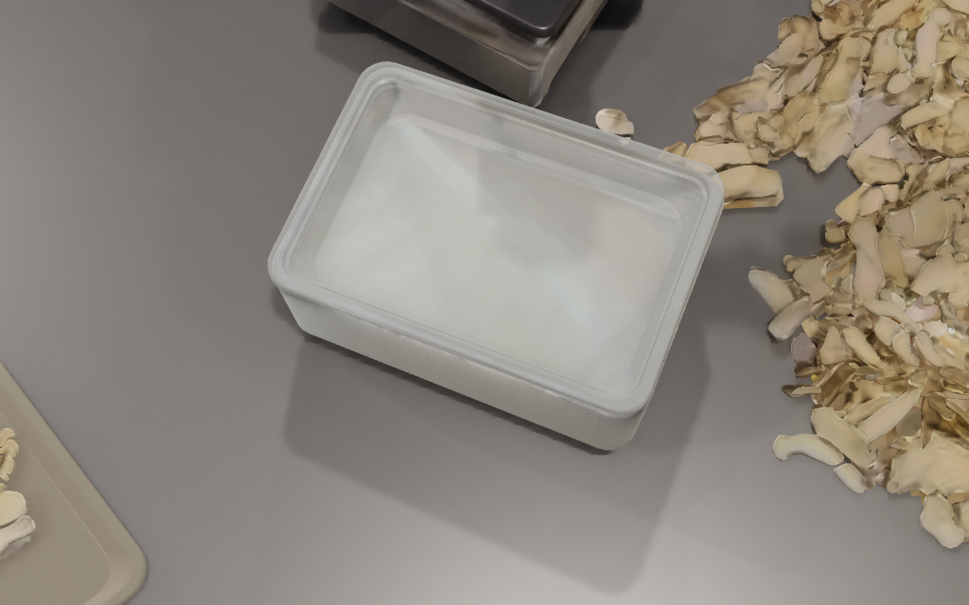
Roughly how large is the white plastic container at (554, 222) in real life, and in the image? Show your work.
True span: about 23.6 cm
Edge pixels: (316, 161), (685, 299)
Span in pixels = sqrt((685 - 316)^2 + (299 - 161)^2) = 394 px
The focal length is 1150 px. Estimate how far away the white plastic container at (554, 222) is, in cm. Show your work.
Distance = focal length * true span / span in pixels = 1150 * 23.6 / 394 = 68.9 cm
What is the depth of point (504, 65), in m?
0.792
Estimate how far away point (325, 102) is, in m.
0.850
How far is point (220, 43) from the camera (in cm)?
86.7
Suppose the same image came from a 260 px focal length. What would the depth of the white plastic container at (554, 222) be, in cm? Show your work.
Distance = focal length * true span / span in pixels = 260 * 23.6 / 394 = 15.6 cm
